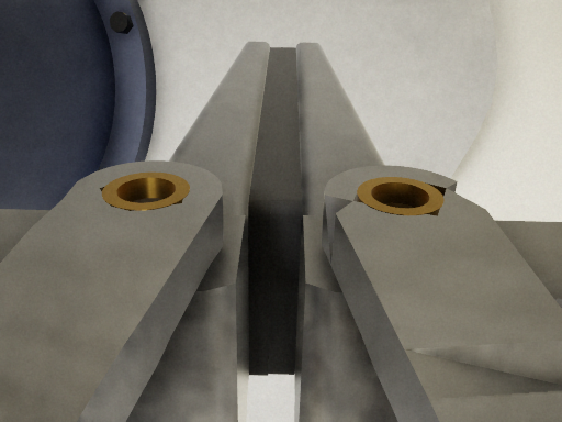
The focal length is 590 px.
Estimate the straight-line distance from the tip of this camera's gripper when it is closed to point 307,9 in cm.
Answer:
19.2

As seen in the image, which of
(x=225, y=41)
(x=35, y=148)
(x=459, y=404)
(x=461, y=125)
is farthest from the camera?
(x=225, y=41)

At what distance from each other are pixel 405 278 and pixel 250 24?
278mm

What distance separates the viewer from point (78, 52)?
0.267 meters

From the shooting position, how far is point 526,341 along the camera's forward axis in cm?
2.7

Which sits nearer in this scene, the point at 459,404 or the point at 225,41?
the point at 459,404

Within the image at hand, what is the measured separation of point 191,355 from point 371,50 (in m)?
0.260

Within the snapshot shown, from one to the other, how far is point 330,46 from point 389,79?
1.28 inches

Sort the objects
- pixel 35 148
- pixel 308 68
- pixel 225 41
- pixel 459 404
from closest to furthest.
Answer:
pixel 459 404 < pixel 308 68 < pixel 35 148 < pixel 225 41

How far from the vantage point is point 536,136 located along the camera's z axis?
301 mm

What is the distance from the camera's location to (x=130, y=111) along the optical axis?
0.299 meters

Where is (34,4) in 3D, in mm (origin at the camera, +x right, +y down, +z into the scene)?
(-101, -85, 241)

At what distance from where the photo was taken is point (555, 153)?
300mm

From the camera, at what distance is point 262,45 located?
4.06 inches

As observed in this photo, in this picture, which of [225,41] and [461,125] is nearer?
[461,125]

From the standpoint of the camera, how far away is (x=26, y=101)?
23.3 cm

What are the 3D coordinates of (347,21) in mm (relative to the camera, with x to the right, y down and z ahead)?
(32, -91, 281)

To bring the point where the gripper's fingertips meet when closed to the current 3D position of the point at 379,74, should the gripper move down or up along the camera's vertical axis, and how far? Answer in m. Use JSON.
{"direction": "up", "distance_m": 0.045}

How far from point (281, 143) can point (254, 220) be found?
1.5 cm

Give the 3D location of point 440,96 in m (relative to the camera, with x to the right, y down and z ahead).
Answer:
(0.075, -0.054, 0.276)

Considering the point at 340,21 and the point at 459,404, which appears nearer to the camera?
the point at 459,404

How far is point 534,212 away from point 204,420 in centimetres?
29.7

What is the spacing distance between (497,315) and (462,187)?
0.297 m

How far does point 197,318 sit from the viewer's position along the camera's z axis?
3.9 cm

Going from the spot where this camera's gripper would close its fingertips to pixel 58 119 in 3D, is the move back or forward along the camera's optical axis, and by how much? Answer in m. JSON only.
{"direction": "forward", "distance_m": 0.147}

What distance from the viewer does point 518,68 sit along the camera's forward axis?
11.79 inches

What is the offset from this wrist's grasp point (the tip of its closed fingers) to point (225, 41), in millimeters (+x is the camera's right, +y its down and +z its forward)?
(-28, -65, 186)
